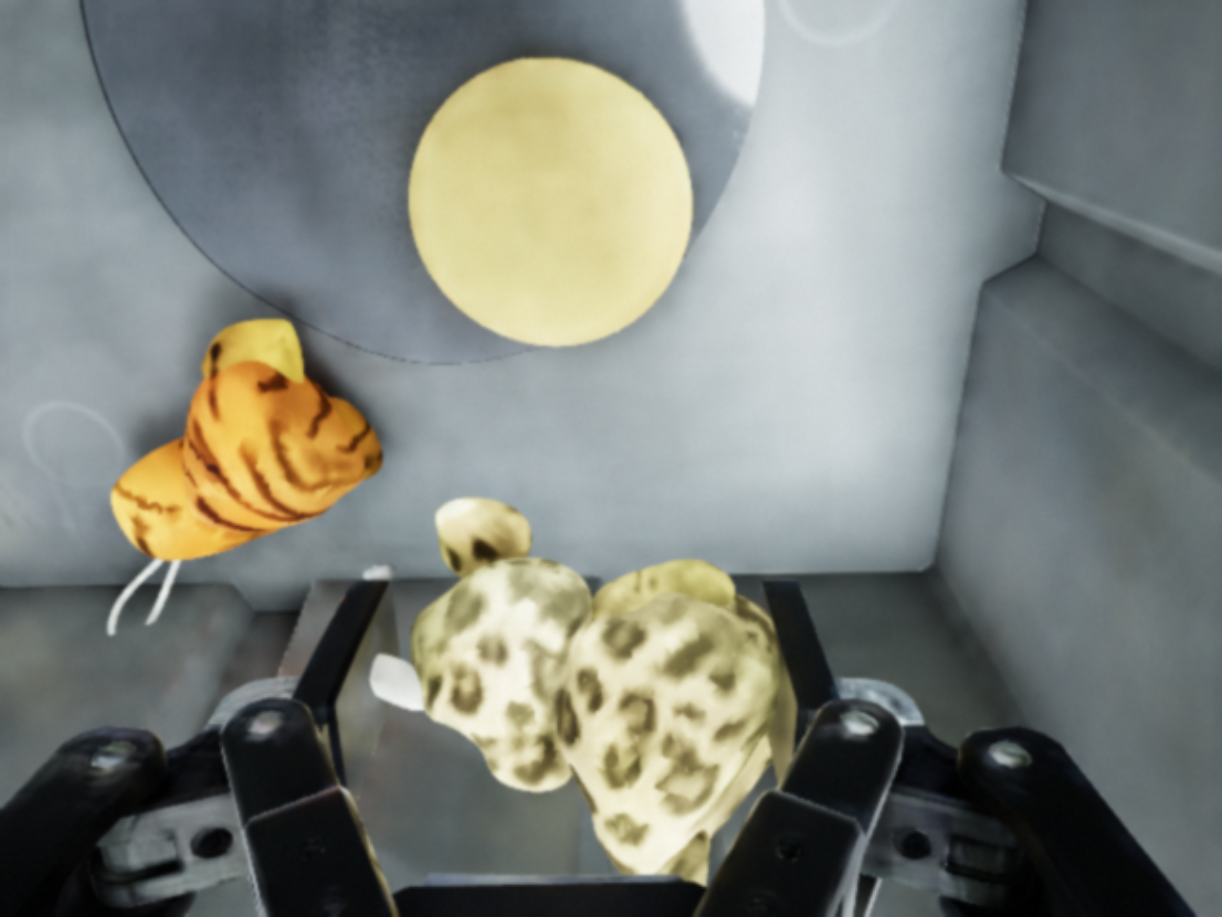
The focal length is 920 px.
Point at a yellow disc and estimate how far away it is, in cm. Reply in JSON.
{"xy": [524, 149], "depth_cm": 22.5}
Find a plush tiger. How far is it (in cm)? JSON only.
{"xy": [237, 491], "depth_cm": 23.3}
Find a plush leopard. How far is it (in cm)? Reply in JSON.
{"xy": [648, 681], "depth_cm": 14.4}
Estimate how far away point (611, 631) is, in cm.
15.0
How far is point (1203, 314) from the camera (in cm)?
17.7
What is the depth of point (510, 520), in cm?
15.9
